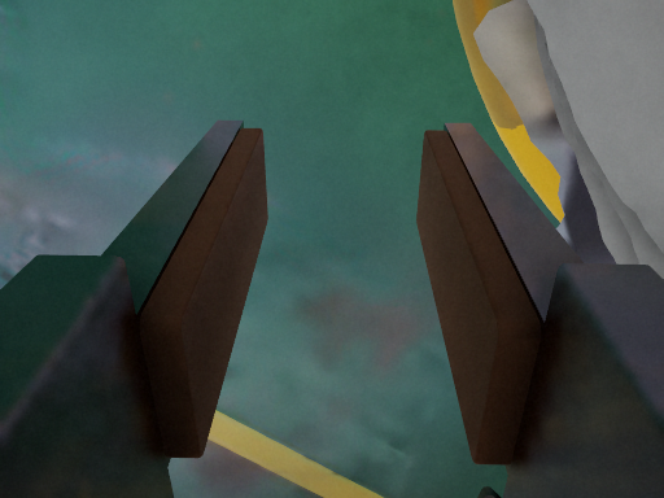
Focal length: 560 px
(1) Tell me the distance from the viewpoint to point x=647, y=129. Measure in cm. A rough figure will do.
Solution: ~12 cm
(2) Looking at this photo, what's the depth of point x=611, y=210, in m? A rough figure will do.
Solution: ~0.15 m
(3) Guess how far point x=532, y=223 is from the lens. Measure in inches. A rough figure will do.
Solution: ~2 in
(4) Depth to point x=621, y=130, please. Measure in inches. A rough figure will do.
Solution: ~5 in
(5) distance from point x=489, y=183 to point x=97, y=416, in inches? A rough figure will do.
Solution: ~2 in
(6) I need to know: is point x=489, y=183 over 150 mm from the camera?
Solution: No
